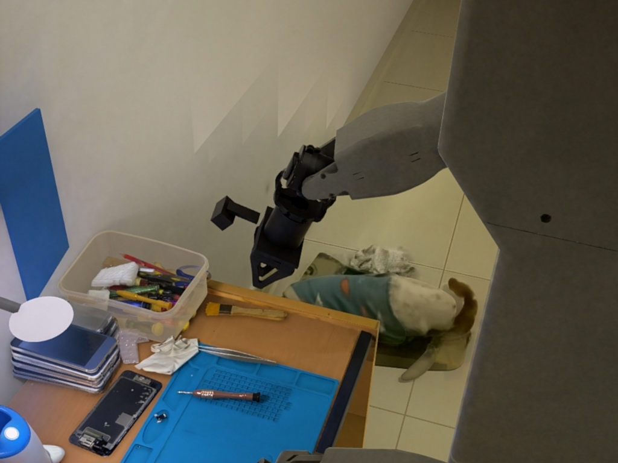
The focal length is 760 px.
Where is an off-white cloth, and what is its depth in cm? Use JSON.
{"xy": [187, 348], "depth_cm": 111.5}
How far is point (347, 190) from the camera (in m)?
0.978
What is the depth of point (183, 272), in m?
1.204
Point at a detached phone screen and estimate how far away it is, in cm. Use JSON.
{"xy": [119, 415], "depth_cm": 102.4}
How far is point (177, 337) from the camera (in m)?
1.145
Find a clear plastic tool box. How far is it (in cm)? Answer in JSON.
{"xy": [169, 255], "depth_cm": 119.9}
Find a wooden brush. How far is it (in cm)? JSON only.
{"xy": [221, 307], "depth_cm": 118.9}
